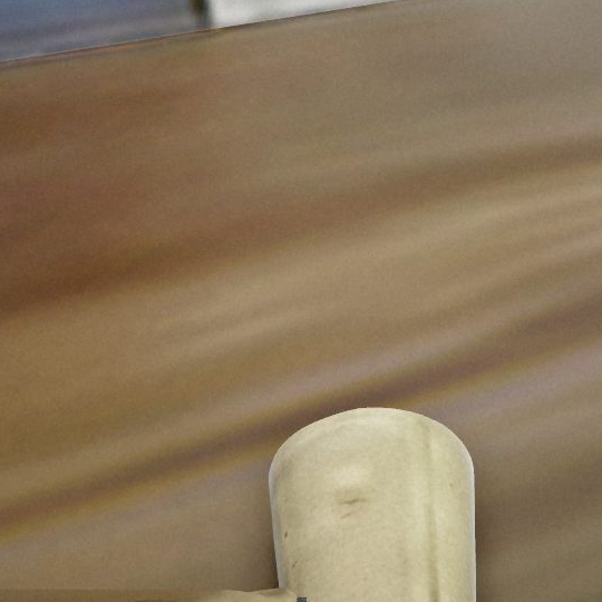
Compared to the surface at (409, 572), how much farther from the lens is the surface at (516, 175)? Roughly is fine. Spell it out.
Four inches
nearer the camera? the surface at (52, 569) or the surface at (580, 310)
The surface at (52, 569)
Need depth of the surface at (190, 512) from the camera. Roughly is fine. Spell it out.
Six inches
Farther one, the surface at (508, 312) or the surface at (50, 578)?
The surface at (508, 312)
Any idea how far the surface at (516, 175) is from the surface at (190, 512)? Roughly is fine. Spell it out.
Three inches
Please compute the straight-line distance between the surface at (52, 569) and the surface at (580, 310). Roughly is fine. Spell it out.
Three inches
